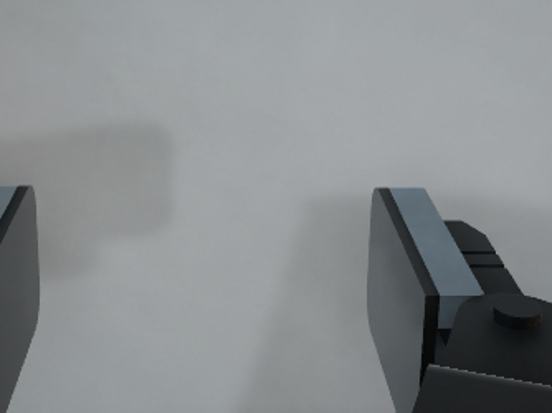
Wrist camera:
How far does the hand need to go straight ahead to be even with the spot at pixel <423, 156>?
about 5.0 cm
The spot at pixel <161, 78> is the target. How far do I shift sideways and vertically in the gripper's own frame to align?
left: 0.8 cm / up: 1.3 cm
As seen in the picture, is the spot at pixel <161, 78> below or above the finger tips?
above
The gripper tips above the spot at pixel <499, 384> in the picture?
yes
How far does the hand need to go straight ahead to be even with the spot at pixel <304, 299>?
about 5.0 cm
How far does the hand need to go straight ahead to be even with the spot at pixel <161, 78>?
about 5.0 cm
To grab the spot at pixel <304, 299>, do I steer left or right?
right
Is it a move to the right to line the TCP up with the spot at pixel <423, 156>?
yes
